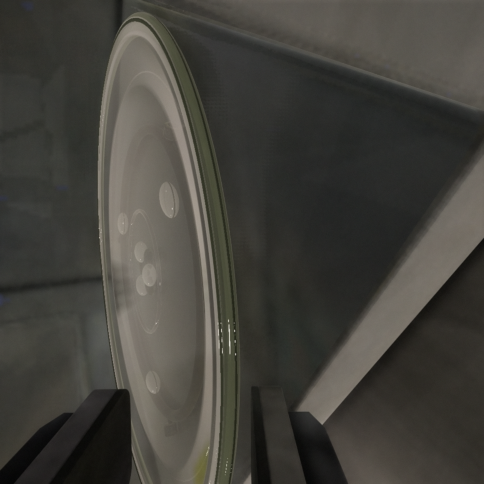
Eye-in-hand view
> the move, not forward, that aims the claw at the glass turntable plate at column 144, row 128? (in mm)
Left: 37 millimetres, up: 86 millimetres
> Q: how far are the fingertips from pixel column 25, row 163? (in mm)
280 millimetres
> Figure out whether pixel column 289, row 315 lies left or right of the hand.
Right
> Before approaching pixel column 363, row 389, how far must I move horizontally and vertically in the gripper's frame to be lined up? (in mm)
Right: 54 millimetres, down: 18 millimetres
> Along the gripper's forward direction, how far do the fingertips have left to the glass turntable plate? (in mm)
95 millimetres
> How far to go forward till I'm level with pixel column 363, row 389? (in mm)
42 millimetres
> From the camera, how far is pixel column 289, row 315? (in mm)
80 millimetres
